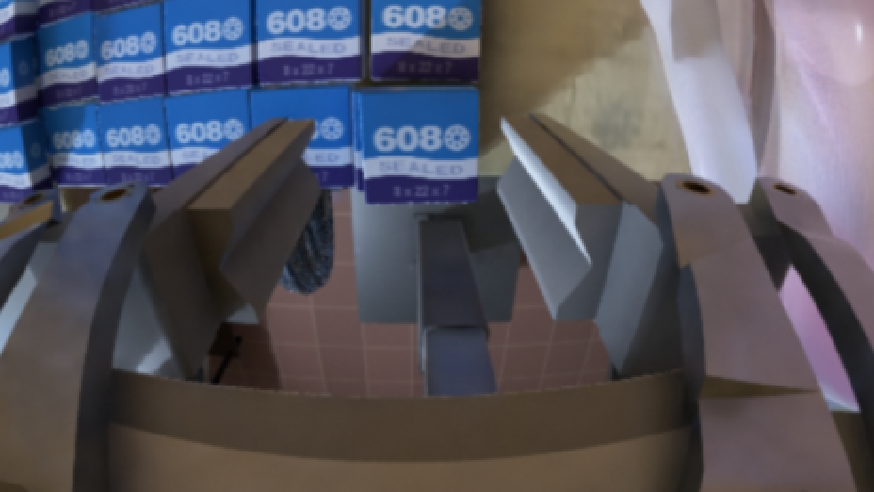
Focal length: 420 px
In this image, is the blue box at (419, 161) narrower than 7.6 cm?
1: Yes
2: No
1
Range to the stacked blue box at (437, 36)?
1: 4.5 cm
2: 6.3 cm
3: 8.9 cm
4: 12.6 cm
4
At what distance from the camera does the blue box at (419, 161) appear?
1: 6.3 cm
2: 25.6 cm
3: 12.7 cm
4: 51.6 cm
3
